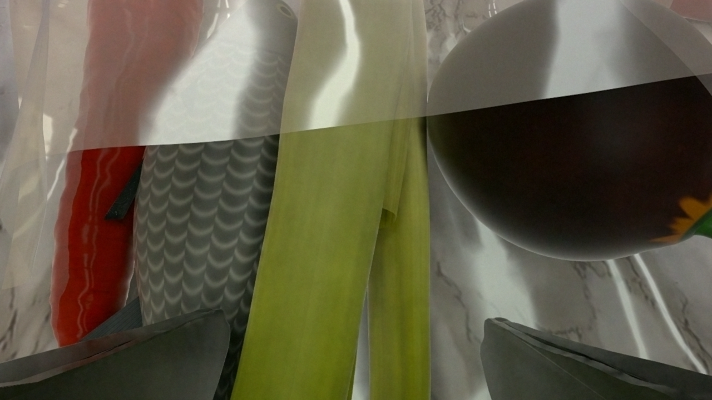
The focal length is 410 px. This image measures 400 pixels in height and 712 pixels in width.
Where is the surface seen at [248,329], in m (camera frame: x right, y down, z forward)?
(-0.020, 0.025, 0.078)

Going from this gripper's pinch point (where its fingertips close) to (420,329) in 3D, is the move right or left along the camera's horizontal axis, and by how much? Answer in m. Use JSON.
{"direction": "right", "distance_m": 0.018}

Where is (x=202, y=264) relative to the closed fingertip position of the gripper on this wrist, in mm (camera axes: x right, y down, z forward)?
(-43, -9, 18)

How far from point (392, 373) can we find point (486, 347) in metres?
0.03

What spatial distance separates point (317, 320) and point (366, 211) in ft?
0.09

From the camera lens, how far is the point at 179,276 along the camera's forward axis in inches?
4.58

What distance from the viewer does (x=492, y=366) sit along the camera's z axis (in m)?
0.10

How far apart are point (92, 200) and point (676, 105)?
0.15 meters

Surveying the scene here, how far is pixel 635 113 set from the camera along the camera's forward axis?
87 millimetres

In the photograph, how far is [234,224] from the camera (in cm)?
12.3

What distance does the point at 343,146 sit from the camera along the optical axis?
0.10m

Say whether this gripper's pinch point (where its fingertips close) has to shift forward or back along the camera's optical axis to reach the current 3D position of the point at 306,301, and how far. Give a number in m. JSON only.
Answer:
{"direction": "back", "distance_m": 0.022}

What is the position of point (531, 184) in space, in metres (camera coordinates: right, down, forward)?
(0.042, -0.004, 0.099)

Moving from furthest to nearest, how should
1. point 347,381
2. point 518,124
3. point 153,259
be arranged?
point 153,259
point 518,124
point 347,381

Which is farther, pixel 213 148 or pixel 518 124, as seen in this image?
pixel 213 148

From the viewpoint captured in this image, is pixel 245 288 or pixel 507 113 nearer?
pixel 507 113

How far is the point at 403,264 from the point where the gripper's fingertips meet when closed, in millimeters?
23

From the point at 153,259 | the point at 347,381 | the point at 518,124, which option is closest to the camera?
the point at 347,381

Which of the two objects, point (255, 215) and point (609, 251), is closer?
point (609, 251)

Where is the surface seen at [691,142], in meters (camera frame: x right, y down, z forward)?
(0.072, -0.012, 0.088)

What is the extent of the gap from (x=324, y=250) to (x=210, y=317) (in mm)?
34

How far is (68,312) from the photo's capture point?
115 millimetres

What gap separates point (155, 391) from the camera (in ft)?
0.23

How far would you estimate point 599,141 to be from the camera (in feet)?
0.29

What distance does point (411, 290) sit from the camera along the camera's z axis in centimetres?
11.1

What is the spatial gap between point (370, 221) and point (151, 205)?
0.236ft

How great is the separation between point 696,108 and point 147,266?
0.14 m
